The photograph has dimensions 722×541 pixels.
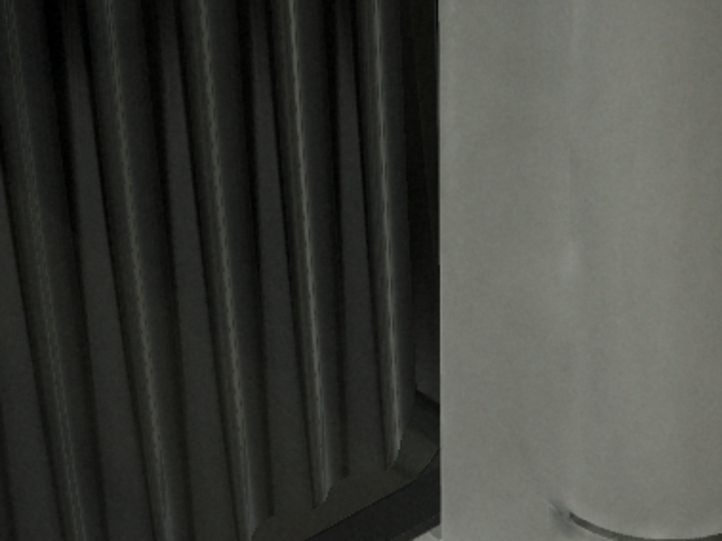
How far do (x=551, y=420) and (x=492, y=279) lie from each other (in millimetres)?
17

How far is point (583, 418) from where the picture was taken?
26.0cm

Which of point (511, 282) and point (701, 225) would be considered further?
point (511, 282)

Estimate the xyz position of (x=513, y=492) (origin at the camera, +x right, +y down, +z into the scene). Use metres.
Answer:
(0.018, 0.026, 0.277)

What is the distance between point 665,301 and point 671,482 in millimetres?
23

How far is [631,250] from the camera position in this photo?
9.66 inches

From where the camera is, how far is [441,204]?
272 mm

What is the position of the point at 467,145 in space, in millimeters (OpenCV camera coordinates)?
(12, -14, 263)

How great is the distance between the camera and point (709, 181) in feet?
0.79

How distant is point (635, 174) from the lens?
24.1 cm

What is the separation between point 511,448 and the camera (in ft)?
0.90

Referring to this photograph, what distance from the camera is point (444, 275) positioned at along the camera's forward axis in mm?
276

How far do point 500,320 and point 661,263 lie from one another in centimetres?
2.9

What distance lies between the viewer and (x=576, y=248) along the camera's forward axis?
0.25 meters

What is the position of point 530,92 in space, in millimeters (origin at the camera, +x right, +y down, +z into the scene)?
(18, -19, 249)

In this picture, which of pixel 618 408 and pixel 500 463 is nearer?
pixel 618 408

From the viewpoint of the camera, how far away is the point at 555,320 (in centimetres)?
25.8

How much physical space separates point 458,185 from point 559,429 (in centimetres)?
3.0

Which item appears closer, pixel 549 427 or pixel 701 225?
pixel 701 225
